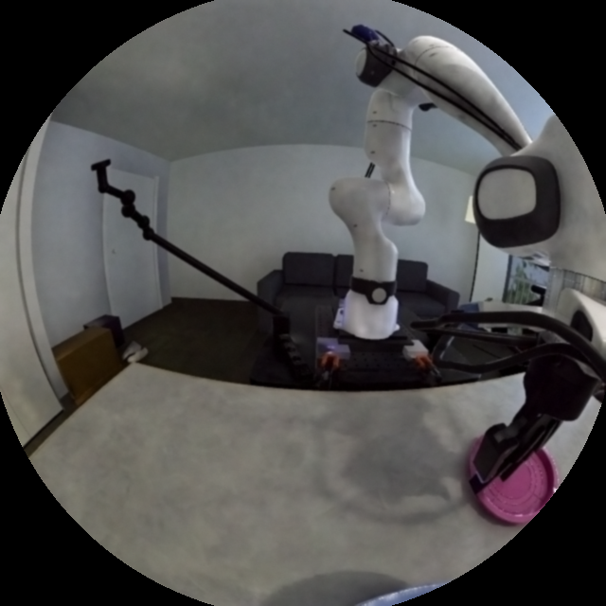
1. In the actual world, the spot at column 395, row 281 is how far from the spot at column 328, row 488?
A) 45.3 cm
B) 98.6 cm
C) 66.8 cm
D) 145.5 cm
A
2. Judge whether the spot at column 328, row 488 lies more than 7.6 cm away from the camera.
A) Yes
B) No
A
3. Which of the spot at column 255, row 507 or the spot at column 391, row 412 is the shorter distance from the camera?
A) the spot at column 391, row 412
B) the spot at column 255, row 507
B
